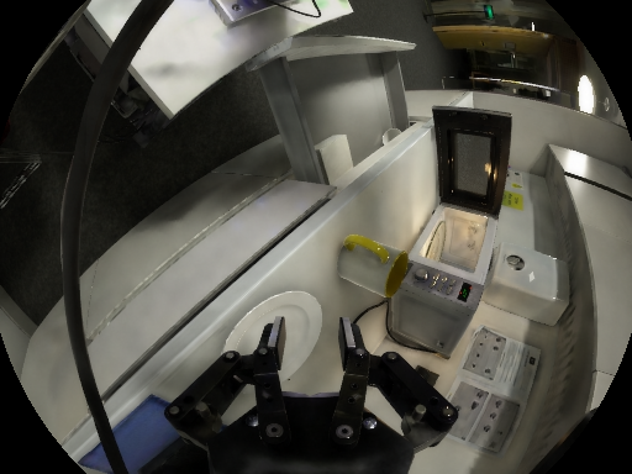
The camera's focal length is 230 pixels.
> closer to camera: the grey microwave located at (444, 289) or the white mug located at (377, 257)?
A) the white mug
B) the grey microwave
A
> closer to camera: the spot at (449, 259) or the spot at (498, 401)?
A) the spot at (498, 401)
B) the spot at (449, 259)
A
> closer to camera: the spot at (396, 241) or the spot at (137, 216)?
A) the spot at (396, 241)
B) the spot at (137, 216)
A
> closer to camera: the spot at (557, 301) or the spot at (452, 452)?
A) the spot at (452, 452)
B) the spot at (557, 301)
A
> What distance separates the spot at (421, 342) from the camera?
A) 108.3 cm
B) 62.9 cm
B
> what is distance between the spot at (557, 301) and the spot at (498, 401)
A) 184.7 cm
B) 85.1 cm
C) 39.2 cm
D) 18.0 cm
C
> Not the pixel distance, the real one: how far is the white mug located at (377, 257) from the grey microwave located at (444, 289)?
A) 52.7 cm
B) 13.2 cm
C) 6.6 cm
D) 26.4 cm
D
